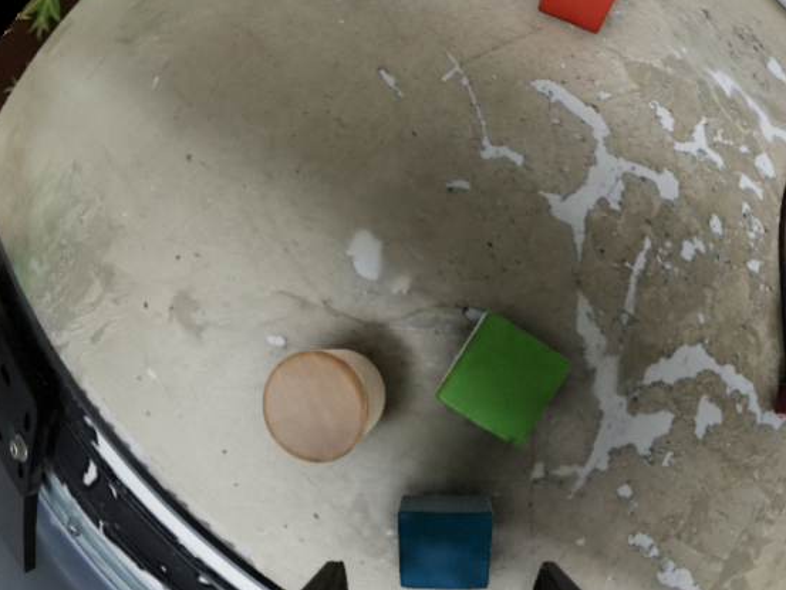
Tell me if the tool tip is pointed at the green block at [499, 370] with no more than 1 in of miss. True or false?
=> False.
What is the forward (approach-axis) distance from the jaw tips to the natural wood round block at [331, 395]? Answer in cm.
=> 1.9 cm.
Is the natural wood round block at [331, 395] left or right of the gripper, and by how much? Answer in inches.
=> Left 1.0 in.
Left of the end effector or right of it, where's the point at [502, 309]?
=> Right.
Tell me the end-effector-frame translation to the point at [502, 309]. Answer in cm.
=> Right 2.0 cm, up 6.1 cm and forward 5.5 cm.
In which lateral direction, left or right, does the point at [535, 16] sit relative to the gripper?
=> Right.
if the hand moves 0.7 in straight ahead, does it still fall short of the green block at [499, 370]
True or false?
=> True.
